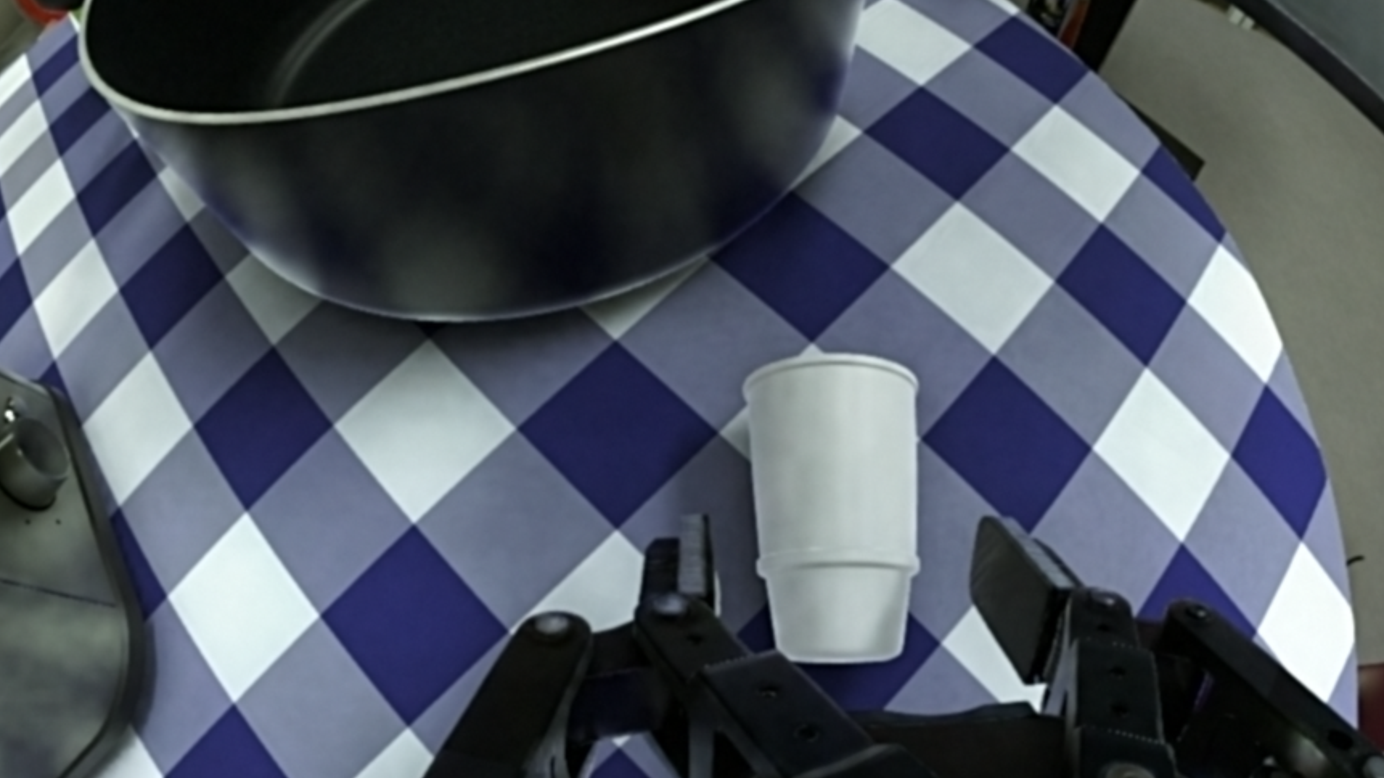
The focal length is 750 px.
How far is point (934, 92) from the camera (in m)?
0.249
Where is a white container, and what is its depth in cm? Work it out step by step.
Position in the image: (846, 494)
Opposite edges: (829, 353), (832, 662)
Size in the image = √((832 − 829)² + (662 − 353)²) = 309 px
True size ≈ 7.1 cm
Distance from the camera = focal length × true size ÷ size in the image = 750 × 7.1 ÷ 309 = 17.2 cm
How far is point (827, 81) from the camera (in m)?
0.178
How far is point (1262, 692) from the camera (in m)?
0.086
